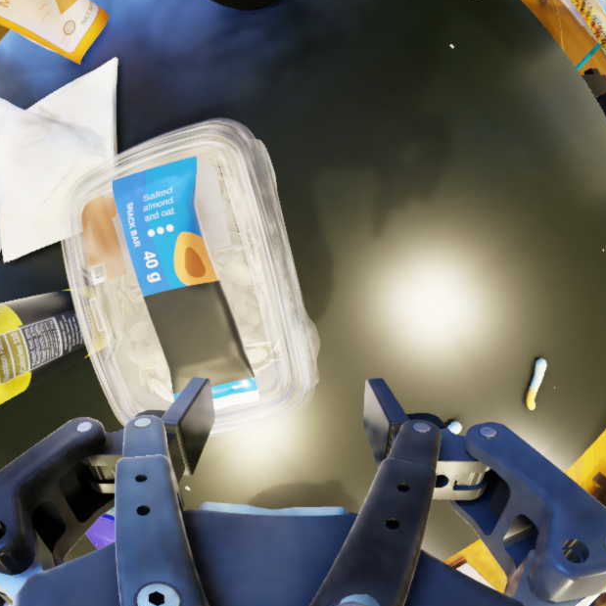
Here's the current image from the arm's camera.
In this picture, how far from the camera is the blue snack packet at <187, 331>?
6.0 in
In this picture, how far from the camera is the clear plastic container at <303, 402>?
6.9 in
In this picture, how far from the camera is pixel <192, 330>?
6.0 in
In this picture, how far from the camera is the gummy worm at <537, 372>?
9.3 in
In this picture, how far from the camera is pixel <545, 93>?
7.9 in
